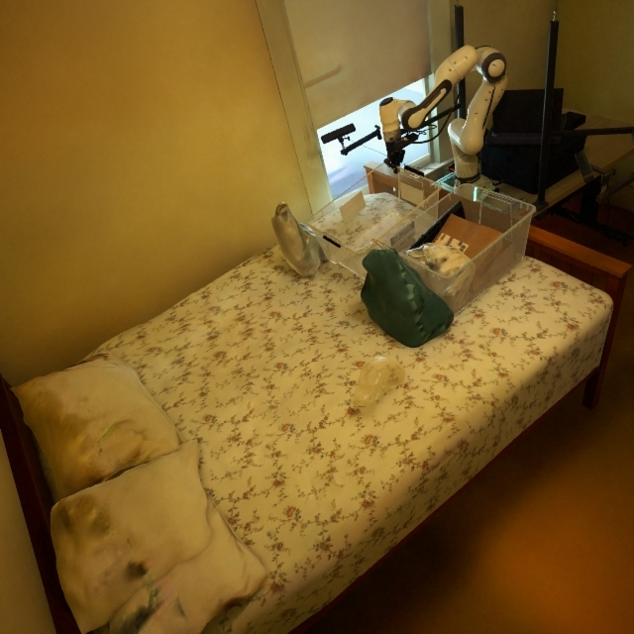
> Depth-wise, the grey bag seen at (x=299, y=245) or the dark green bag seen at (x=411, y=313): which comes first? Use a full sentence.
Of the grey bag seen at (x=299, y=245) and the dark green bag seen at (x=411, y=313), the shallower in depth is the dark green bag.
> Need depth of the spot at pixel (x=183, y=255) from the camera. Use a full sentence.
As far as I can tell, the spot at pixel (x=183, y=255) is 2.77 m from the camera.
> From where this photo was taken, how far away is the container seen at (x=490, y=264)? Use a full sentence.
Relative to the camera, the container seen at (x=490, y=264) sits at a depth of 2.12 m.
